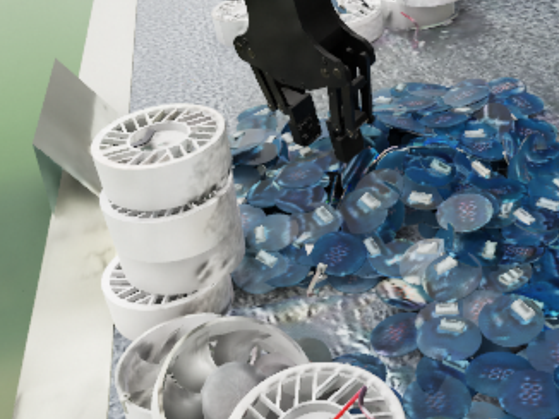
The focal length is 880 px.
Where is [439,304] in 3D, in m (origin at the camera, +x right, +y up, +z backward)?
(0.087, -0.052, -0.476)

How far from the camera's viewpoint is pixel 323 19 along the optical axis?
471mm

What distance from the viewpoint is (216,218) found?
18.83 inches

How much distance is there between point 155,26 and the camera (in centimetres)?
95.7

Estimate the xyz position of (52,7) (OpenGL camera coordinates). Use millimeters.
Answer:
(-283, 251, -1103)

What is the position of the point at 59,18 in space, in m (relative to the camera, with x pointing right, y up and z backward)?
(-0.265, 0.230, -1.065)

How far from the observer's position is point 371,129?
0.587 metres

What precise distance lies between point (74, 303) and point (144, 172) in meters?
0.136

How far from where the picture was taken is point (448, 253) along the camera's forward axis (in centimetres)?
49.0

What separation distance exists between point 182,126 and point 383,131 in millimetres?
155

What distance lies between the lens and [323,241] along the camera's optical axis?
20.86 inches

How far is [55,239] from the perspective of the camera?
621 millimetres

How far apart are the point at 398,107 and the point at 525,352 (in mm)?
250

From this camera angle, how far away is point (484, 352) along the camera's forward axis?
453 mm

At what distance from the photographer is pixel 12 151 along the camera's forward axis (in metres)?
0.776
